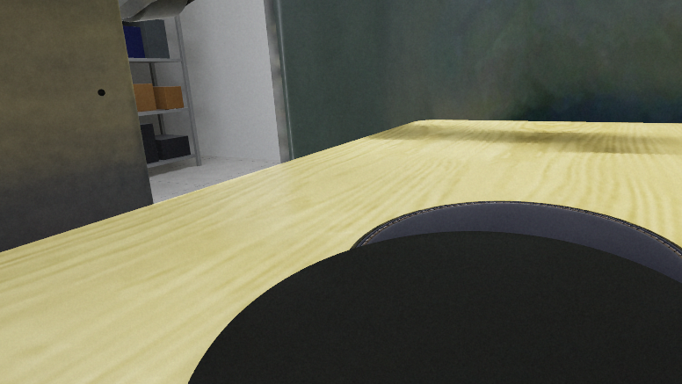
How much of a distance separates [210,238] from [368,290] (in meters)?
0.095

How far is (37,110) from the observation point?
0.257 m

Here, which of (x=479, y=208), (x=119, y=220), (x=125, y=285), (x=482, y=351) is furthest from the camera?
(x=119, y=220)

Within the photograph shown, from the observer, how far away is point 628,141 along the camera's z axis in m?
0.307

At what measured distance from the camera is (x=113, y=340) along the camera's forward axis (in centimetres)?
12.2

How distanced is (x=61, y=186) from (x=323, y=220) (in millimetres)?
165

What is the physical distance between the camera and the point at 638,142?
0.298 metres

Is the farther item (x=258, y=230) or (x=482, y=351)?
(x=258, y=230)

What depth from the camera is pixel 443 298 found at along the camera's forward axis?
0.330 ft

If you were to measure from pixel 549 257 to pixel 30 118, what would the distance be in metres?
0.266

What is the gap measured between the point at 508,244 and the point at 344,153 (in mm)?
226

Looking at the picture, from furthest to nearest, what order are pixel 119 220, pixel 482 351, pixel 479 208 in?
pixel 119 220
pixel 479 208
pixel 482 351

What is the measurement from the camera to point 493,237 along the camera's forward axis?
13.1cm

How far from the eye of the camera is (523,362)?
0.248 feet

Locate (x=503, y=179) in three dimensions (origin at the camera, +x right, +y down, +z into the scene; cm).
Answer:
(9.6, -0.7, 22.8)

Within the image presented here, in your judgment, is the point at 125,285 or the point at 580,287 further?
the point at 125,285

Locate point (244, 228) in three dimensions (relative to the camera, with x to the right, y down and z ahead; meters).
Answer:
(-0.037, 0.015, 0.191)

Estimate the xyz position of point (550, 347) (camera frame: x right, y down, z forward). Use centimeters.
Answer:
(4.2, 3.1, 7.8)

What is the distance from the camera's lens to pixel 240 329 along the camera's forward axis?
0.330ft

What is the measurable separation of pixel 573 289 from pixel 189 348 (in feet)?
0.312

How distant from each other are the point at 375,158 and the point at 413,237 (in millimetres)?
178

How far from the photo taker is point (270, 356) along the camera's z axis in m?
0.090

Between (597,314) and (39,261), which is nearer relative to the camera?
(597,314)
